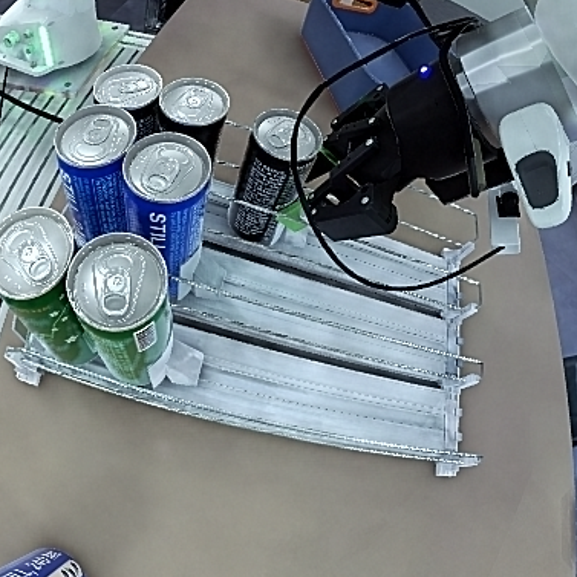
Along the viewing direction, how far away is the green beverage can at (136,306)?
19.0 cm
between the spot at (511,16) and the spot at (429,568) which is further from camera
the spot at (429,568)
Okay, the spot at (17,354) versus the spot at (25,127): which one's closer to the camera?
the spot at (17,354)
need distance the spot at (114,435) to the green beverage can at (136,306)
15.0 cm
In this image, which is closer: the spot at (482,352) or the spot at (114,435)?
the spot at (114,435)
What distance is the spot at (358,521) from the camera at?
29.9 cm
